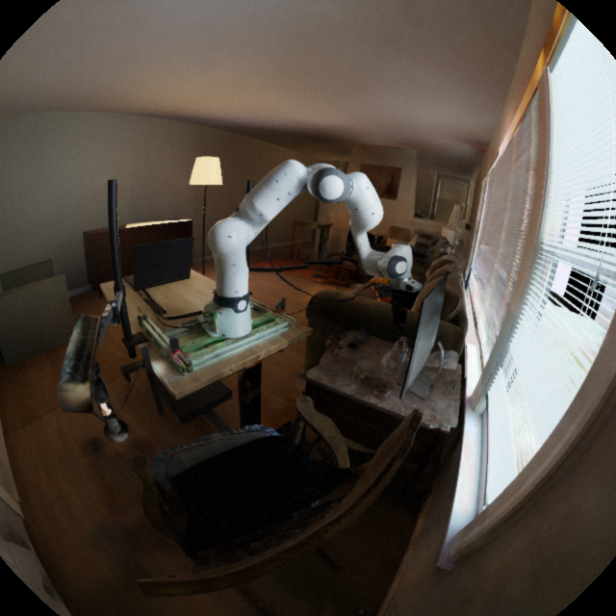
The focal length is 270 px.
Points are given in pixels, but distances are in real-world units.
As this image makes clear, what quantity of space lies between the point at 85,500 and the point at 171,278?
130.0 centimetres

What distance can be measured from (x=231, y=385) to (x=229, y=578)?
1.671 m

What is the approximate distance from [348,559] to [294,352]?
1656 millimetres

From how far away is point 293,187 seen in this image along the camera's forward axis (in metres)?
0.718

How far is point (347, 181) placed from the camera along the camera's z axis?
691 mm

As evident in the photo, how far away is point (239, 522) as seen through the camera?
40.2 cm

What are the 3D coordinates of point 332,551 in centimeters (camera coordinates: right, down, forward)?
(10.2, 101.1, 81.4)

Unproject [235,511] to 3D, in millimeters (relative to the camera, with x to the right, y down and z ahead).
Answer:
(-145, 405, 424)

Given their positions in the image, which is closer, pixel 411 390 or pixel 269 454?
pixel 269 454

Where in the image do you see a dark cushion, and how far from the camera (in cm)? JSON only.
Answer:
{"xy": [250, 487], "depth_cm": 48.9}

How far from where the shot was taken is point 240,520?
406 mm

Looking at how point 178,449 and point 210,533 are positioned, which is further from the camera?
point 178,449

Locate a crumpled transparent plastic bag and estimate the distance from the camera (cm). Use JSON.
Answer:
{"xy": [386, 386], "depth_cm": 100.1}

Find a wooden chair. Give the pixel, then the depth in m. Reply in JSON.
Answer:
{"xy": [311, 535], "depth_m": 0.250}

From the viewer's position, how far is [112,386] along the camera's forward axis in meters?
1.510

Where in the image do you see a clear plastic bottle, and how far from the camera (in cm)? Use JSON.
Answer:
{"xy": [400, 350], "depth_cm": 105.7}

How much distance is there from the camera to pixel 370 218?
2.630 feet

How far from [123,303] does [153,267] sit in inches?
22.90

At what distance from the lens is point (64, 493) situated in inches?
28.32

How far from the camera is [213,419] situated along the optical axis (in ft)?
4.370

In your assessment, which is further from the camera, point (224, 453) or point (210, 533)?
point (224, 453)
